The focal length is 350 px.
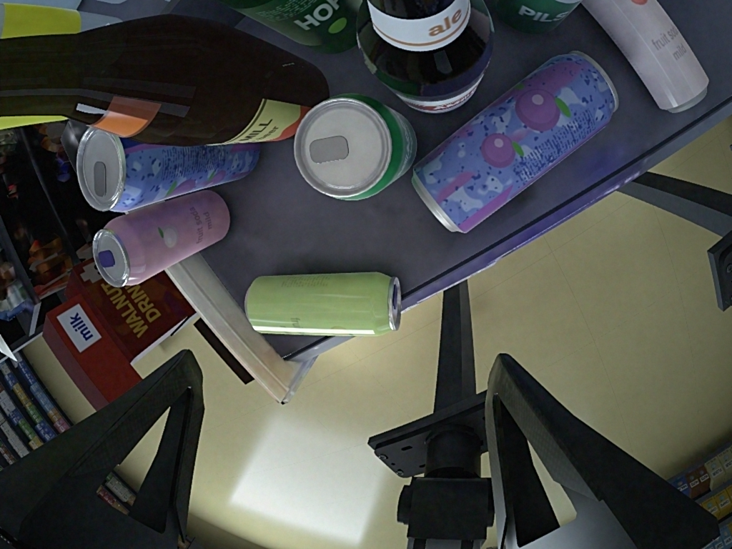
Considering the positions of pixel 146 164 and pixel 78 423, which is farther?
pixel 146 164

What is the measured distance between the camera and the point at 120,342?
0.99 metres

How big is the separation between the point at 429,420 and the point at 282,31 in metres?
0.40

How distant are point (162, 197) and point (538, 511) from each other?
0.876 ft

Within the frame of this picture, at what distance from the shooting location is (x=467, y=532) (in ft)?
0.71

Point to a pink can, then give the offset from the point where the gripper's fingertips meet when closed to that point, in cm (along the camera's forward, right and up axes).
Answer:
(126,253), offset (11.1, -16.9, 4.6)

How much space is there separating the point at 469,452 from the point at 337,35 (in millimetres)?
398

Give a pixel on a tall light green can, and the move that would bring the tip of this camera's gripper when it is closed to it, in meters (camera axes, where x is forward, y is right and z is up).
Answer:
(337, 309), offset (0.189, -0.016, 0.000)

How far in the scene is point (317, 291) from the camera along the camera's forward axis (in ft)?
0.98

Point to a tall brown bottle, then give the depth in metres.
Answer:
(149, 61), 0.100 metres

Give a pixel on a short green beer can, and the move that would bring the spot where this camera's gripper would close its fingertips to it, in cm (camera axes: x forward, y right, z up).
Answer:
(362, 145), offset (7.8, 0.7, 10.1)

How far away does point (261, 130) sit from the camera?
0.20 m

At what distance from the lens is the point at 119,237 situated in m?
0.21

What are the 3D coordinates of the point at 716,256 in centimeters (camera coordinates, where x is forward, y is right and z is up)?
(22.2, 35.7, 1.8)

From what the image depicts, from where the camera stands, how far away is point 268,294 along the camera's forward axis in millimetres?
311

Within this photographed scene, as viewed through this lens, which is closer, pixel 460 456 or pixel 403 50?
pixel 403 50

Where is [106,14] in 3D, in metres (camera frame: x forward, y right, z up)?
(0.281, -0.357, 0.357)

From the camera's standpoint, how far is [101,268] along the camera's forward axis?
229mm

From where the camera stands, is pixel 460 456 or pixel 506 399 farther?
pixel 460 456

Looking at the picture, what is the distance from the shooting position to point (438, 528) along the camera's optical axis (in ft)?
0.74

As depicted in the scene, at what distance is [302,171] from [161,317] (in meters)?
1.26

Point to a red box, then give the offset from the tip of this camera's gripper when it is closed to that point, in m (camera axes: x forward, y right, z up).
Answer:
[66,331], offset (0.754, -1.016, -0.164)

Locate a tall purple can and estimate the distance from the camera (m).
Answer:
(525, 150), 0.203 m
